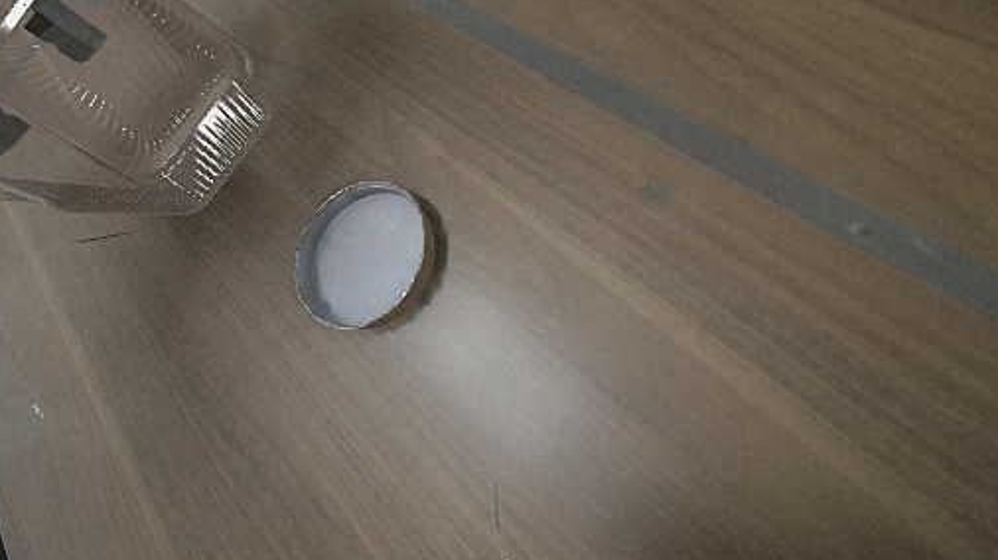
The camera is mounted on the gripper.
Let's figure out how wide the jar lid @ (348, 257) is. 8.5 cm
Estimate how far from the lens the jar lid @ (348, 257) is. 24.2 cm
